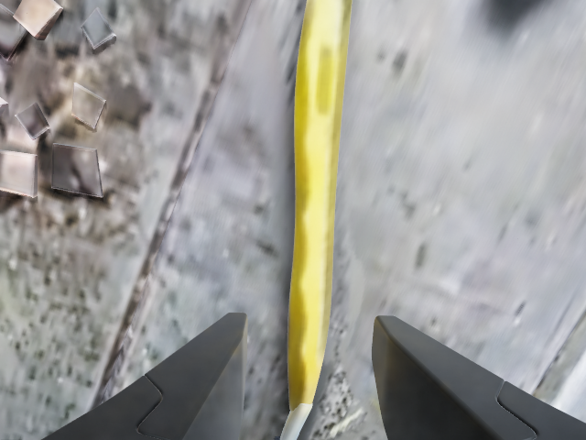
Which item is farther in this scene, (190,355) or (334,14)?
(334,14)

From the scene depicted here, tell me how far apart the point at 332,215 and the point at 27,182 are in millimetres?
84

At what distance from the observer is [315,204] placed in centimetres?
13.3

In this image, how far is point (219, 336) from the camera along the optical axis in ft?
0.294

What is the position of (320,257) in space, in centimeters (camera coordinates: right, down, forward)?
(0.8, 1.0, 13.8)

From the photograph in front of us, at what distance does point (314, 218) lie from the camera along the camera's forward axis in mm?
135

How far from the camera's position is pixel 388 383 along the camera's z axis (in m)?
0.094

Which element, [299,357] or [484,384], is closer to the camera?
[484,384]

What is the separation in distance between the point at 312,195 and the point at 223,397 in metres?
0.066

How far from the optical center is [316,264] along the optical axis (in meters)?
0.139

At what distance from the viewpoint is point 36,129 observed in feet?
0.448

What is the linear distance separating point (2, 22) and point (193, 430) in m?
0.118

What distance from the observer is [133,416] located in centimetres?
6.1

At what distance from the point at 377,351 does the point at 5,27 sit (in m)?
0.121

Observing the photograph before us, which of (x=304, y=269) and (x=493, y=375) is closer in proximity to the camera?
(x=493, y=375)

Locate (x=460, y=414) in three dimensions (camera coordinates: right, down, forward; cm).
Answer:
(2.2, 2.6, 6.7)

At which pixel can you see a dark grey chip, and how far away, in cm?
(85, 179), 14.1 cm

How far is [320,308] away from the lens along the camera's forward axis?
143mm
